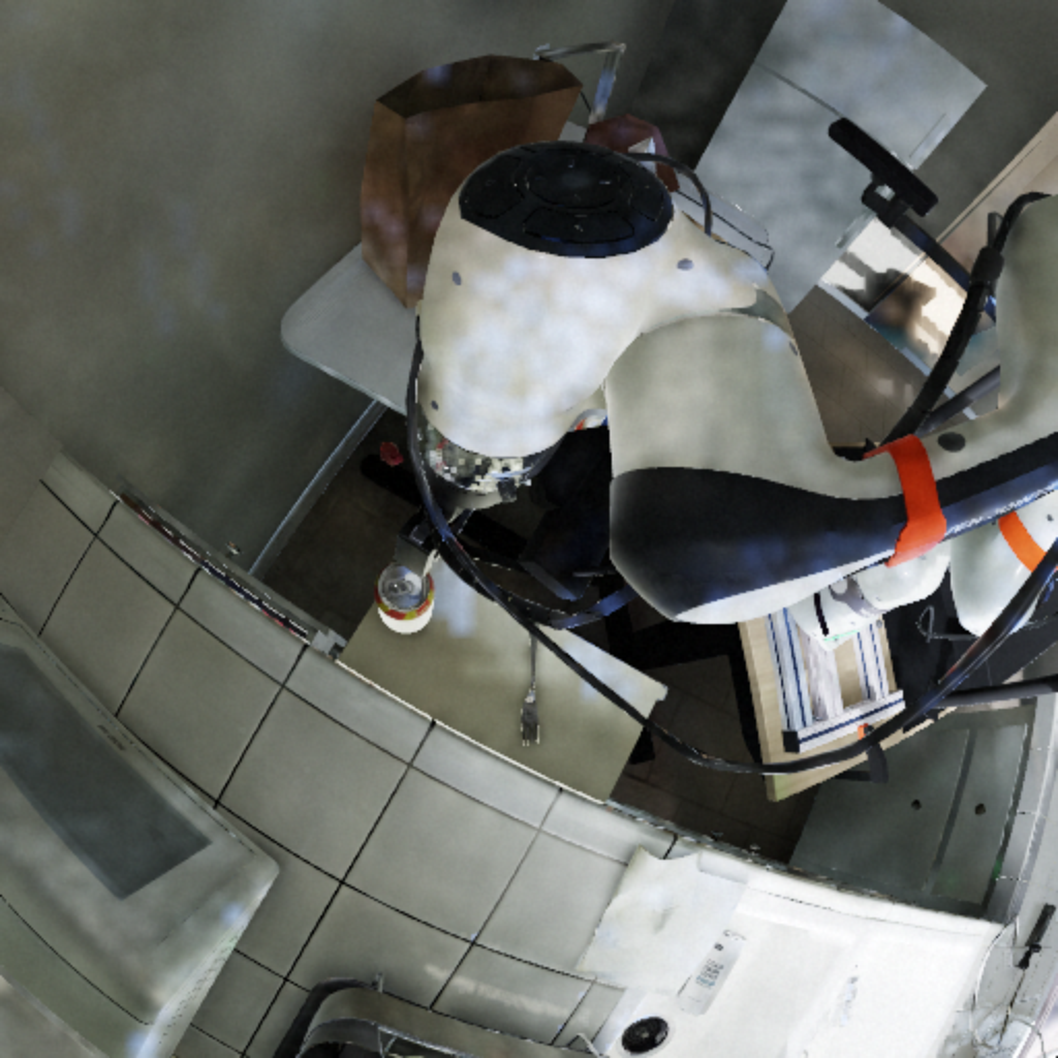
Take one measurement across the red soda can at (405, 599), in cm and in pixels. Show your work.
Real span ≈ 6.5 cm
Edges: (374, 587), (431, 609)
Span in the image = √((431 - 374)² + (609 - 587)²) = 61 px
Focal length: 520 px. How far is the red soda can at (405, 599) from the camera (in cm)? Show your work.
Distance = focal length · real span / span in the image = 520 · 6.5 / 61 = 55.4 cm
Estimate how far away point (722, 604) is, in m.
0.18
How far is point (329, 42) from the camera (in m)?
0.48
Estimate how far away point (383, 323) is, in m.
0.88
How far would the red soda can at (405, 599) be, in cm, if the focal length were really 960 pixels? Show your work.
Distance = focal length · real span / span in the image = 960 · 6.5 / 61 = 102.3 cm
